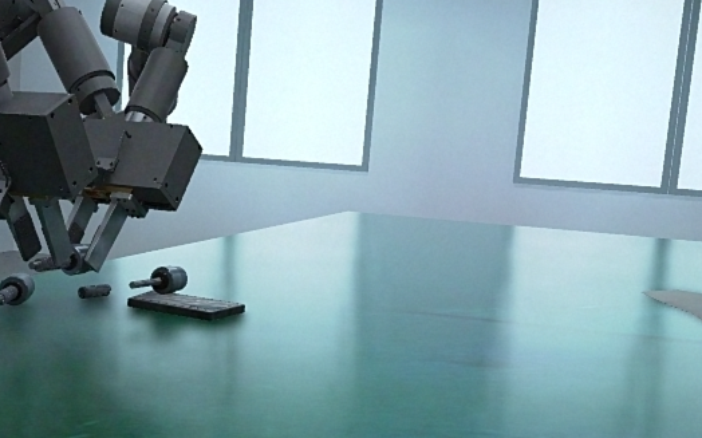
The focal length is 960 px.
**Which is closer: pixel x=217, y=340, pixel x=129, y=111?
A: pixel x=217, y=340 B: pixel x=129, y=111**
A

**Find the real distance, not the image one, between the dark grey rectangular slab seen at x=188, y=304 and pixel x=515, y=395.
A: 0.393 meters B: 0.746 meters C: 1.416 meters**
A

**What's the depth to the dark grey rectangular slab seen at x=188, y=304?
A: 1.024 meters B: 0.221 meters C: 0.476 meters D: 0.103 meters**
A

